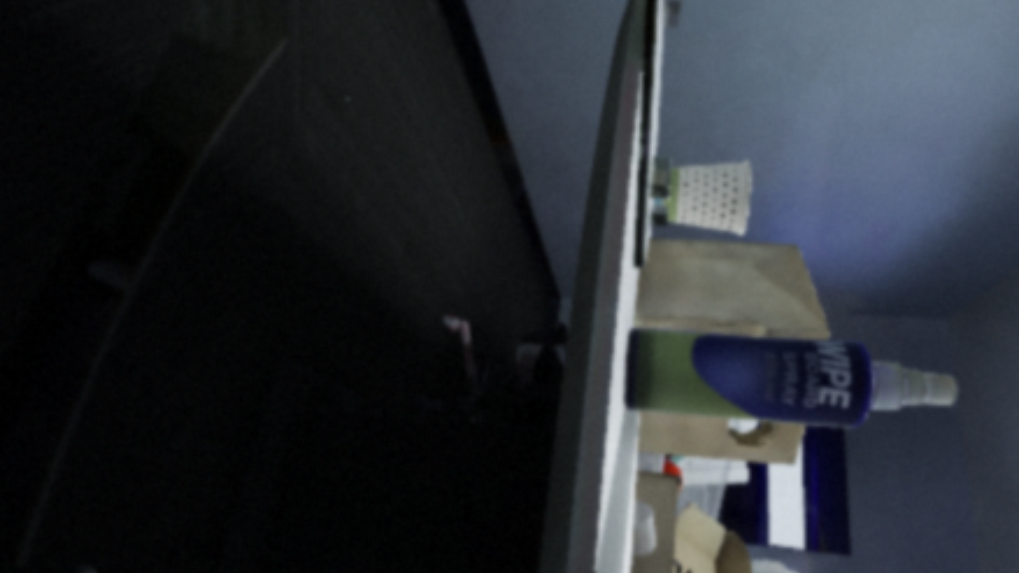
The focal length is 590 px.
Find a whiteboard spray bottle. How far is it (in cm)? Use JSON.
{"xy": [685, 373], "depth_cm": 33.7}
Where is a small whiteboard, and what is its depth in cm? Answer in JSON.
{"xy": [647, 124], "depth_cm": 35.4}
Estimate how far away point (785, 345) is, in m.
0.342
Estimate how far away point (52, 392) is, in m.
0.788
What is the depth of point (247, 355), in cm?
116.5
